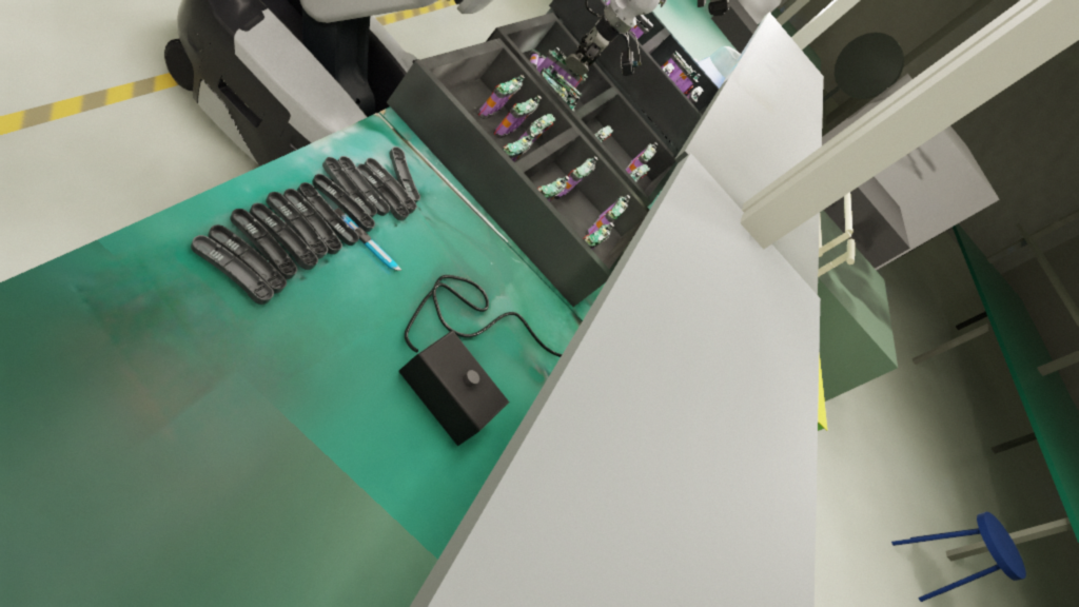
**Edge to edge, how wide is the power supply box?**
139 mm

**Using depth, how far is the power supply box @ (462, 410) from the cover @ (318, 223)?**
371 mm

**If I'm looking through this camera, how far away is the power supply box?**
911 mm

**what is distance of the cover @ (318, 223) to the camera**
993 mm

